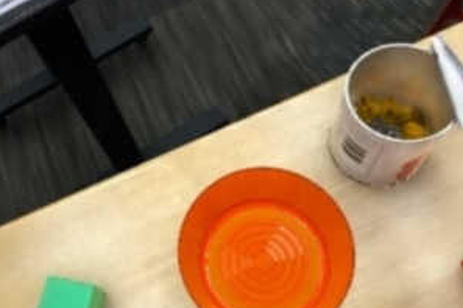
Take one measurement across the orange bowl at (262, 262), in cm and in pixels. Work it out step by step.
Actual size ≈ 12.2 cm
Edges: (177, 254), (355, 254)
Size in the image = 355 − 177 = 178 px
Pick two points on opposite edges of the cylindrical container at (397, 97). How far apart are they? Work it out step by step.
Actual size ≈ 8.4 cm
Edges: (376, 48), (425, 158)
Size in the image = √((425 − 376)² + (158 − 48)²) = 120 px
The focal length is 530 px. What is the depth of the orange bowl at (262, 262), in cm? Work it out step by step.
Distance from the camera = focal length × actual size / size in the image = 530 × 12.2 / 178 = 36.3 cm
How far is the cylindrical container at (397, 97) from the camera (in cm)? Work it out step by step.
Distance from the camera = focal length × actual size / size in the image = 530 × 8.4 / 120 = 37.1 cm
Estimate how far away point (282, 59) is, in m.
1.633
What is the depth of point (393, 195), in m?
0.415
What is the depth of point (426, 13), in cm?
163.2
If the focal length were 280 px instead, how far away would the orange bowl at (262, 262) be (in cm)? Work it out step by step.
Distance from the camera = focal length × actual size / size in the image = 280 × 12.2 / 178 = 19.2 cm
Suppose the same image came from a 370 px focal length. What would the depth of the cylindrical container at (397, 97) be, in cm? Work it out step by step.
Distance from the camera = focal length × actual size / size in the image = 370 × 8.4 / 120 = 25.9 cm
